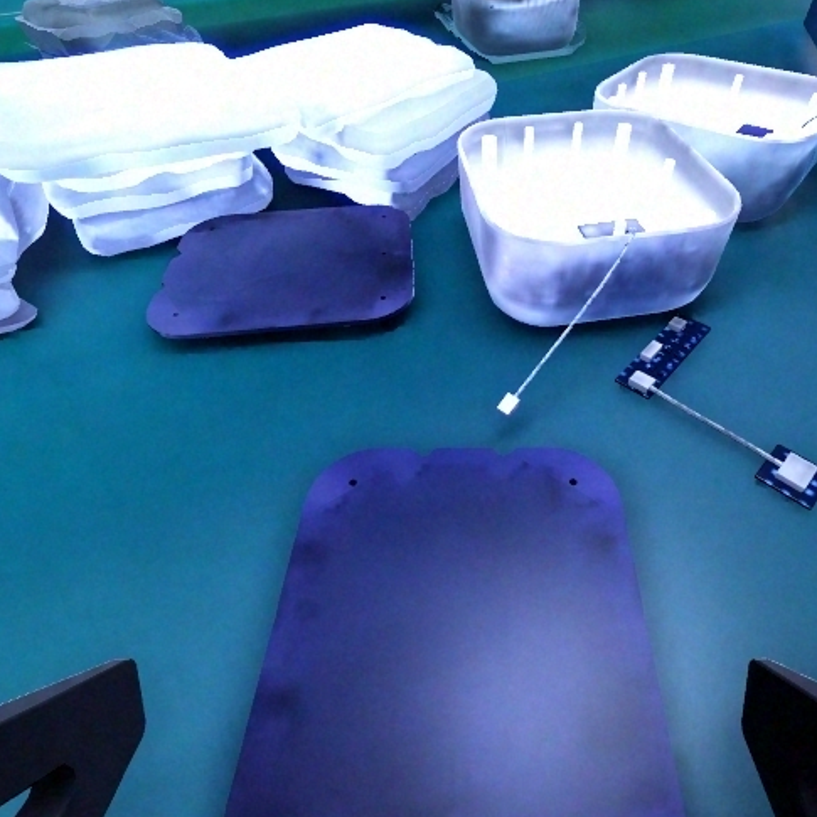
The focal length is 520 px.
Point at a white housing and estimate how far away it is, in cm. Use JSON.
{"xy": [630, 246], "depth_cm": 16.6}
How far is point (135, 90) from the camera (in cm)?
21.9
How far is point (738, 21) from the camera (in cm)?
48.7
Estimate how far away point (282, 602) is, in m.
0.121
